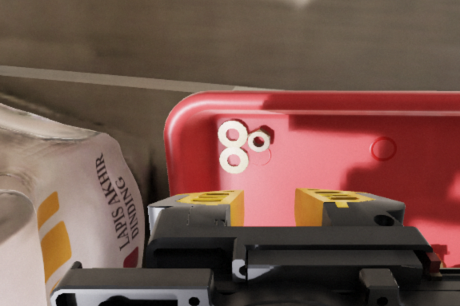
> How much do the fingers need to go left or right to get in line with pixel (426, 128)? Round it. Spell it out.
Right: nine centimetres.
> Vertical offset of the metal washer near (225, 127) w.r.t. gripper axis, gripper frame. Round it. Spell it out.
Up: two centimetres.
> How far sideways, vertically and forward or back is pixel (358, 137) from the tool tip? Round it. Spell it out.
Right: six centimetres, up: one centimetre and forward: six centimetres.
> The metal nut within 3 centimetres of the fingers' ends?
No.
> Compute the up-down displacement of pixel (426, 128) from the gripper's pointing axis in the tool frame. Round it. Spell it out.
Up: two centimetres.
